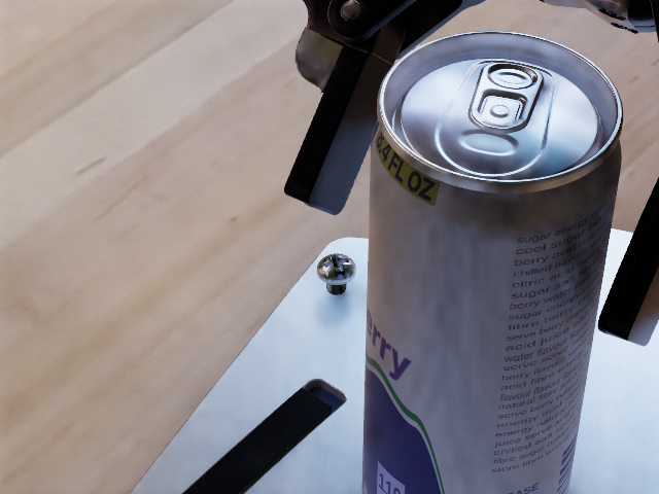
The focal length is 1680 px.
From this vantage point, how far off is pixel (206, 279) (m)? Answer in JSON. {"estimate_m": 0.53}
Is pixel (37, 378) more than 0.2m from where the picture was taken? Answer in JSON. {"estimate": true}
Depth to pixel (20, 99), please. (Unit: m) Answer in JSON. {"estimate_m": 0.60}
